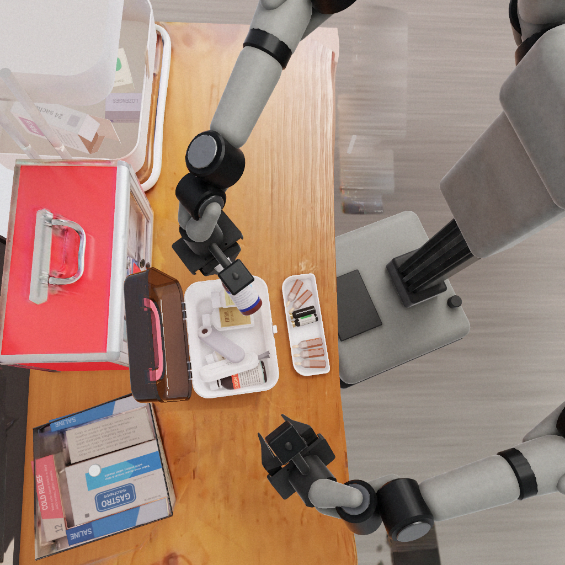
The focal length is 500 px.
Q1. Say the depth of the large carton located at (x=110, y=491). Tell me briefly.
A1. 85.8 centimeters from the camera.

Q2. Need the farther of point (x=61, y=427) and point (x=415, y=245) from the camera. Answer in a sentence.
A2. Point (x=415, y=245) is deeper.

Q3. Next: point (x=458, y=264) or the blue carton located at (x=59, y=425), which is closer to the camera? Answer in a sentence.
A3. It looks like the blue carton located at (x=59, y=425) is nearer.

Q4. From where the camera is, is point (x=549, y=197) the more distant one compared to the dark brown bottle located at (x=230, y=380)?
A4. no

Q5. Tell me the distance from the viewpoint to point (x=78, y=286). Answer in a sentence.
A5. Its depth is about 79.3 centimeters.

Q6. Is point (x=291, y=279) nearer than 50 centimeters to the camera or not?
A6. no

